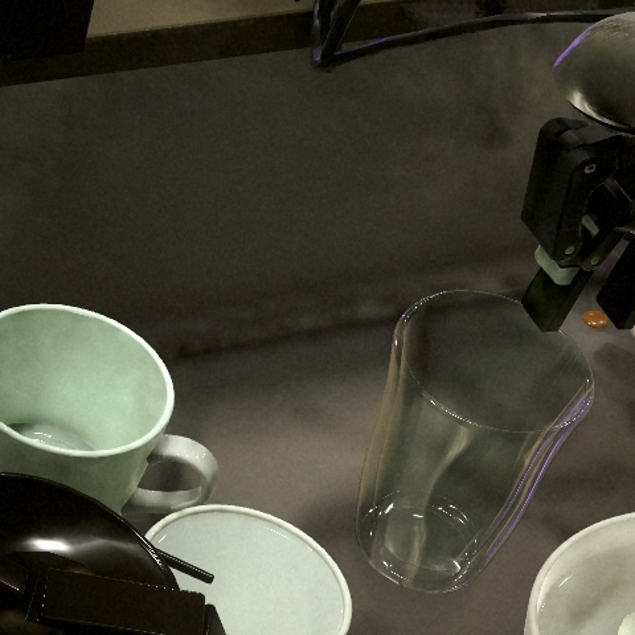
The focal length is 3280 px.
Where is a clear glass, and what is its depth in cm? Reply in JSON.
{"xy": [465, 423], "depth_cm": 134.4}
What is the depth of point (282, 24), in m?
1.41
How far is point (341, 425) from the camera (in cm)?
149.5
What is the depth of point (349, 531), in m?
1.45
